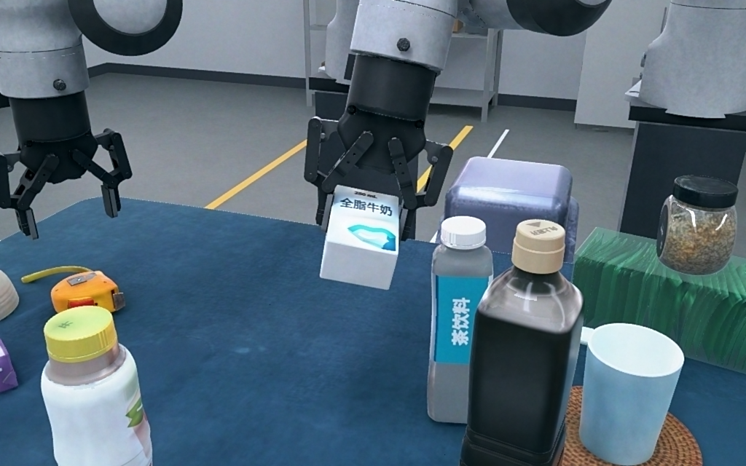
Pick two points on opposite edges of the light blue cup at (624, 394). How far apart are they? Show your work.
True size ≈ 7.5 cm
Edges: (582, 394), (673, 395)
Size in pixels = √((673 - 582)² + (395 - 394)²) = 91 px
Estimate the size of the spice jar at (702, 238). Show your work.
True size ≈ 8.4 cm
Edges: (657, 231), (734, 244)
Size in pixels = √((734 - 657)² + (244 - 231)²) = 78 px
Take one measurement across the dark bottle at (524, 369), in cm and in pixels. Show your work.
True size ≈ 7.2 cm
Edges: (469, 363), (573, 375)
Size in pixels = √((573 - 469)² + (375 - 363)²) = 105 px
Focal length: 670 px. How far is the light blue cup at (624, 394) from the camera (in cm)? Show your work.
Distance from the camera = focal length × true size / size in pixels = 670 × 7.5 / 91 = 55.2 cm
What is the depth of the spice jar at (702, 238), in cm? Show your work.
Distance from the camera = focal length × true size / size in pixels = 670 × 8.4 / 78 = 72.2 cm
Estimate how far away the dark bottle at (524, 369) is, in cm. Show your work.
Distance from the camera = focal length × true size / size in pixels = 670 × 7.2 / 105 = 45.9 cm
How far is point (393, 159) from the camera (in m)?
0.615
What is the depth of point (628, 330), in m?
0.614
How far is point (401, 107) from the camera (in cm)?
58.6
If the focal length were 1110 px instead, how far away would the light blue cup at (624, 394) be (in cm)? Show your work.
Distance from the camera = focal length × true size / size in pixels = 1110 × 7.5 / 91 = 91.5 cm
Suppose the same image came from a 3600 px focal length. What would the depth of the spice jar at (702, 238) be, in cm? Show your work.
Distance from the camera = focal length × true size / size in pixels = 3600 × 8.4 / 78 = 387.7 cm
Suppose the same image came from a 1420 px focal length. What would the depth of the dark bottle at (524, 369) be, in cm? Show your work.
Distance from the camera = focal length × true size / size in pixels = 1420 × 7.2 / 105 = 97.4 cm
